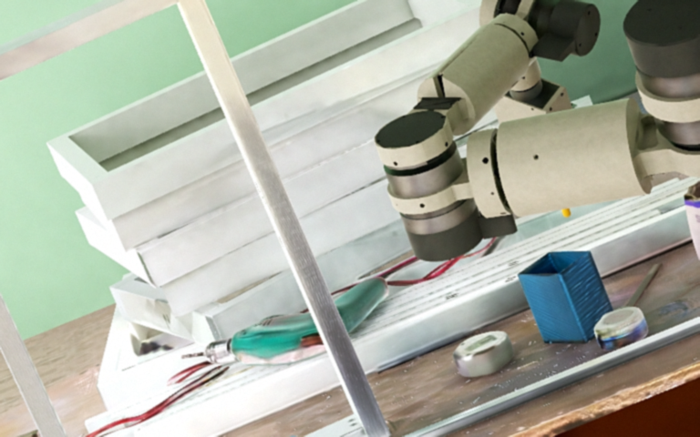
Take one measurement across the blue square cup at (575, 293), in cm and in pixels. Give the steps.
Actual size ~ 9.0 cm
Endpoints: (532, 311), (603, 283)
Size in pixels = sqrt((603 - 532)**2 + (311 - 283)**2) = 76 px
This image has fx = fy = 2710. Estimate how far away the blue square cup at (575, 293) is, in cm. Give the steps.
Depth = focal length * actual size / size in pixels = 2710 * 9.0 / 76 = 320.9 cm
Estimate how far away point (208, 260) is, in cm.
345.8
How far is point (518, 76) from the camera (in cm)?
281.5
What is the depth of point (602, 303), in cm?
312.6
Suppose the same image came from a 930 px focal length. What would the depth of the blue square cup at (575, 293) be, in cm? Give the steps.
Depth = focal length * actual size / size in pixels = 930 * 9.0 / 76 = 110.1 cm
